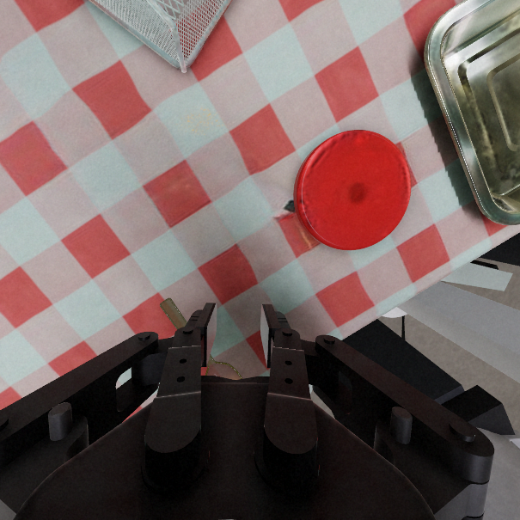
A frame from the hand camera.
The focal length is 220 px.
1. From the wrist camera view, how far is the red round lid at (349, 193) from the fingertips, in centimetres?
13.2 cm
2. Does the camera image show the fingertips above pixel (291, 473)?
yes
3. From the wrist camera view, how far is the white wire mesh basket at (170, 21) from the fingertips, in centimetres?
18.6 cm
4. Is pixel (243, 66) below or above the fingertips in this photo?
above
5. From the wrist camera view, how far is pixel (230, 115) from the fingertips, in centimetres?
15.6 cm
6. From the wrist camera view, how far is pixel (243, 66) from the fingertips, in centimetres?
19.0 cm
